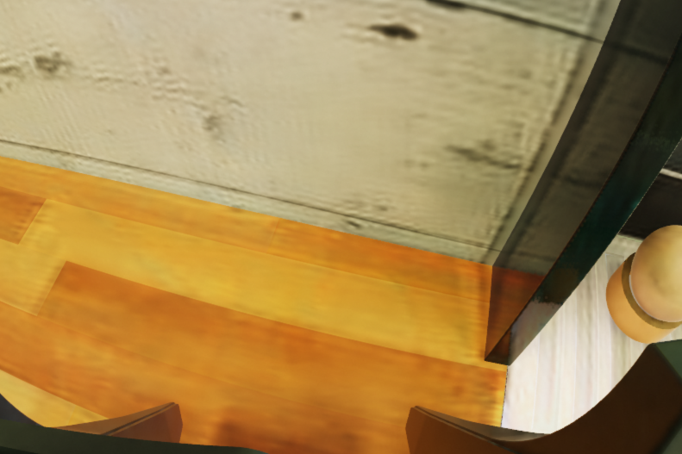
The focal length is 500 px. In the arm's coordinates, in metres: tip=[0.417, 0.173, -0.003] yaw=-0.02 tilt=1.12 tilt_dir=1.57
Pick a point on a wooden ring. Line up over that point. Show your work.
Wooden ring: pixel (637, 331)
Where the gripper would land: (295, 433)
Offset right in the picture: about 0.149 m
Offset up in the picture: about 0.031 m
Picture right, in the arm's axes = (cos(yaw), sin(yaw)) = (cos(-0.02), sin(-0.02)) = (1.000, -0.020)
Picture up, in the arm's axes = (-sin(yaw), cos(yaw)) = (0.020, 1.000)
Move = offset right * picture right + offset up * picture up = 0.149 * (1.000, -0.020) + 0.031 * (0.020, 1.000) = (0.150, 0.028) m
New position = tip + move = (0.417, 0.173) + (0.150, 0.028) = (0.567, 0.201) m
Length of the move = sqrt(0.150^2 + 0.028^2) = 0.153 m
Lined up to begin with (within 0.02 m)? 0.153 >= 0.02, so no
